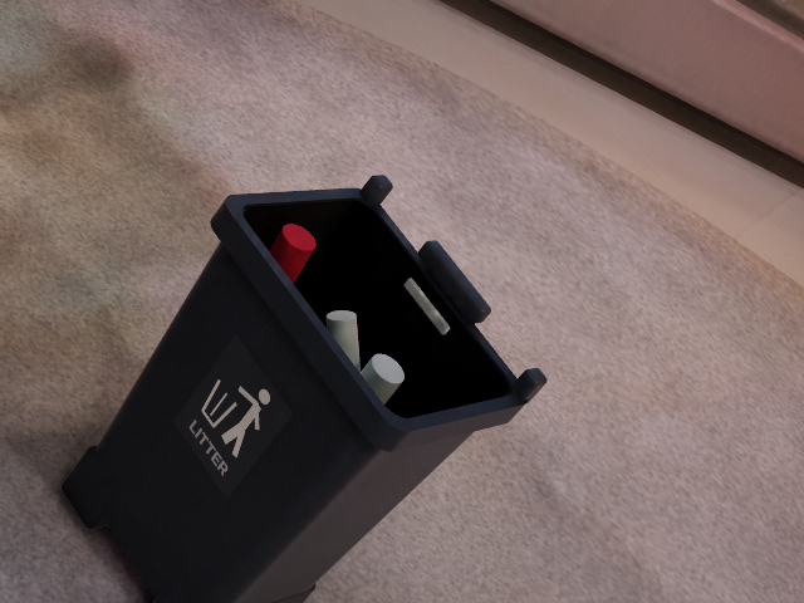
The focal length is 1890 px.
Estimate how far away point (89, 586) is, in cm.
155.7
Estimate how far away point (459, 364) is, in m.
1.542
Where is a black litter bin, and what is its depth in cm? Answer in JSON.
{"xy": [273, 363], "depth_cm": 144.5}
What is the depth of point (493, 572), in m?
1.915
